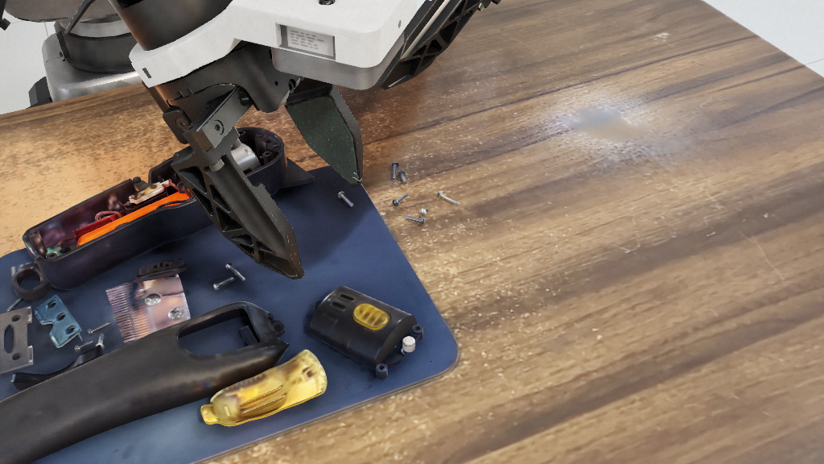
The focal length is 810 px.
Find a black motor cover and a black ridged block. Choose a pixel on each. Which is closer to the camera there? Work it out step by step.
Black motor cover: pixel (388, 333), depth ≈ 39.1 cm
Black ridged block: pixel (175, 267), depth ≈ 44.2 cm
Compare the depths: 39.1 < 44.2
Answer: black motor cover
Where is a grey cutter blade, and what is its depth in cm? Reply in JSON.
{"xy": [24, 312], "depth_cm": 42.9}
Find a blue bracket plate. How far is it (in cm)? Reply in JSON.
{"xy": [43, 311], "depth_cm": 42.6}
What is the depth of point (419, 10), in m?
0.446
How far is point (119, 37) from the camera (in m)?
0.644
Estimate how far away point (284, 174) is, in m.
0.491
